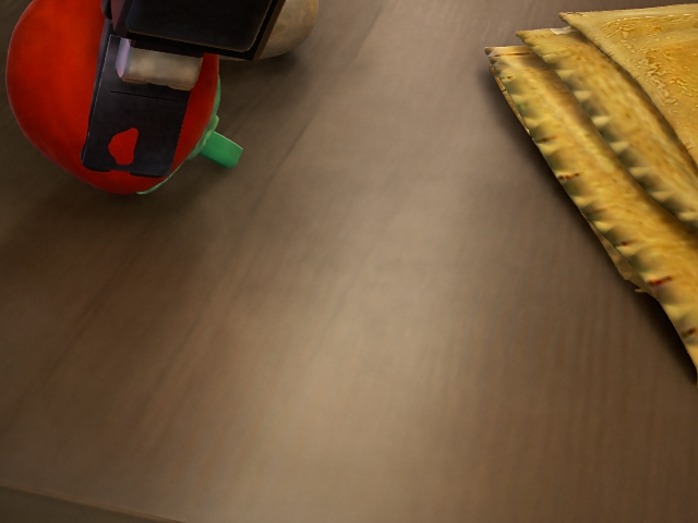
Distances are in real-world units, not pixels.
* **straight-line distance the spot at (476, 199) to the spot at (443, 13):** 0.13 m
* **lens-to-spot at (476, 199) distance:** 0.35 m
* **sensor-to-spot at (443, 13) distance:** 0.46 m
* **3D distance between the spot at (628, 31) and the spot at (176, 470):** 0.22 m
